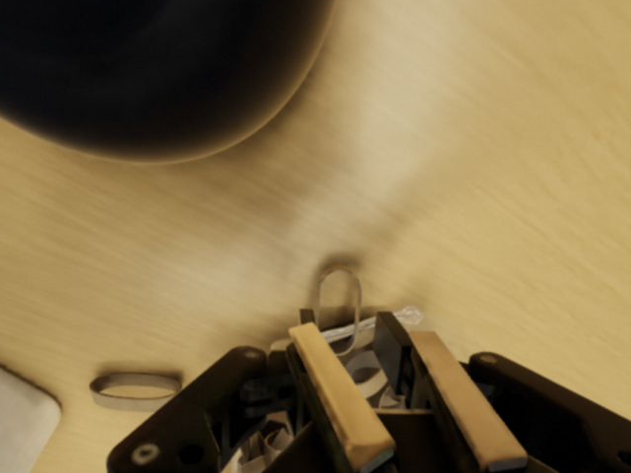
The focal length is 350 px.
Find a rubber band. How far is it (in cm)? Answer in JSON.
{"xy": [128, 402], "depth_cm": 22.7}
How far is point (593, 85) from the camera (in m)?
0.16
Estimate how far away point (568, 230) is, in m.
0.20
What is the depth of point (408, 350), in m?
0.13
